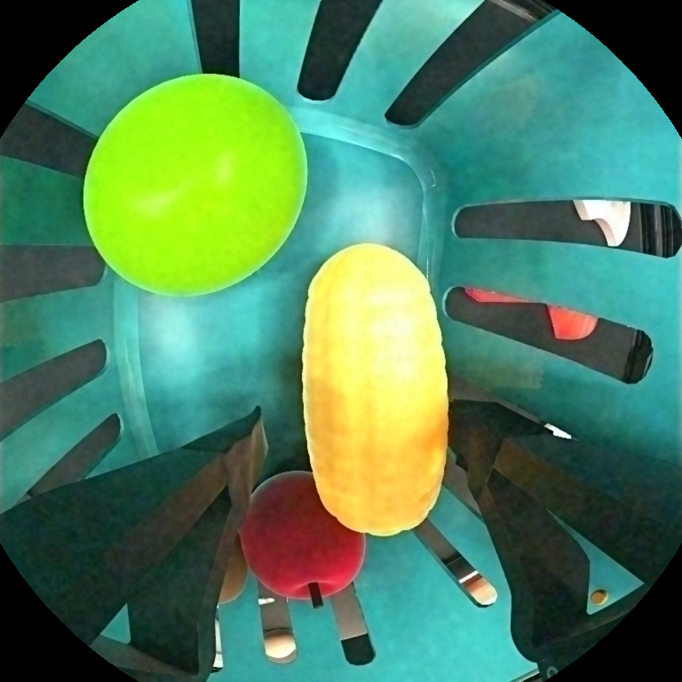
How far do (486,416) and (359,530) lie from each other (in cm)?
4.9

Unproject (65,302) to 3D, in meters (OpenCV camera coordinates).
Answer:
(-0.077, -0.011, 0.048)

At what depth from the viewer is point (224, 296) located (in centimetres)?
8.4

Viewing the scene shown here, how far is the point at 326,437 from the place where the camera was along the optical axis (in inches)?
2.48

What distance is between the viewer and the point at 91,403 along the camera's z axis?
62mm

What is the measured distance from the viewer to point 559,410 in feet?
0.189

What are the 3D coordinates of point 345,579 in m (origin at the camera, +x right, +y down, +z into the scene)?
(0.002, 0.082, 0.069)

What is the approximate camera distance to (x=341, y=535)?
0.246ft

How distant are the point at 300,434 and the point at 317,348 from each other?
0.060 m

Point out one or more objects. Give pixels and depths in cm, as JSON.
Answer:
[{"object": "green ball", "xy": [193, 199], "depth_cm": 3.5}, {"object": "toy corn cob", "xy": [371, 368], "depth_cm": 5.4}]

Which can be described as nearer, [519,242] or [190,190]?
[190,190]

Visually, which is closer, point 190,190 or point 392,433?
point 190,190

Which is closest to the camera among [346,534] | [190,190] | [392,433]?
[190,190]

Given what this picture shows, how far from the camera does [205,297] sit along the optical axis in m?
0.082

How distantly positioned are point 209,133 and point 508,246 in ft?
0.271

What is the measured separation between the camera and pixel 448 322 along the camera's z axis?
3.73 inches

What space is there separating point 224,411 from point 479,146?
0.428 ft

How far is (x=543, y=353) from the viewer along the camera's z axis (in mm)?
63
